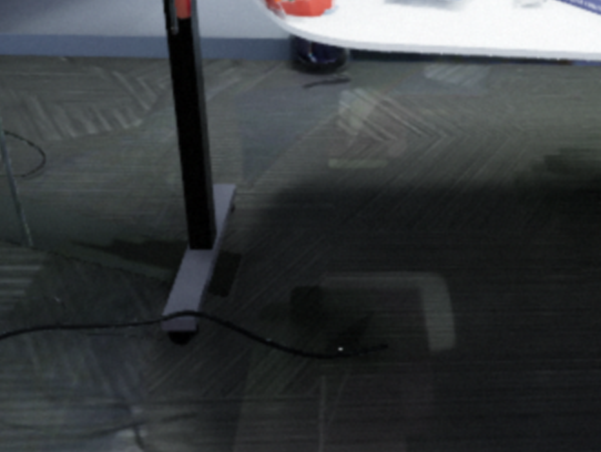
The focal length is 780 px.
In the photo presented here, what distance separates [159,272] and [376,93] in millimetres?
1273

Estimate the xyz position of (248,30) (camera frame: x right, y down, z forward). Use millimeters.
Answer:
(-188, -764, 3130)

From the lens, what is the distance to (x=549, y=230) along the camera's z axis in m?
1.969

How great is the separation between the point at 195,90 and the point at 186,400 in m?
0.600

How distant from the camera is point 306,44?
2963mm

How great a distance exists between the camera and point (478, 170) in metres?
2.285

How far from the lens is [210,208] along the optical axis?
5.832 feet

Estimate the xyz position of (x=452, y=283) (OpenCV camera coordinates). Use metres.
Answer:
(0.354, 0.134, 1.786)

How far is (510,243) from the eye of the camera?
1.924 metres

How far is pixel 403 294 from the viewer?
5.776 feet

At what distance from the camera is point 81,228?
6.777ft

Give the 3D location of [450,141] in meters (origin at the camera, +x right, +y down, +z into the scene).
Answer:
(0.484, -0.274, 2.470)

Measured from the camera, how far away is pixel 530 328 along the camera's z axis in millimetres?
1623

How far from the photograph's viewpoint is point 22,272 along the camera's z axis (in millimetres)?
1918
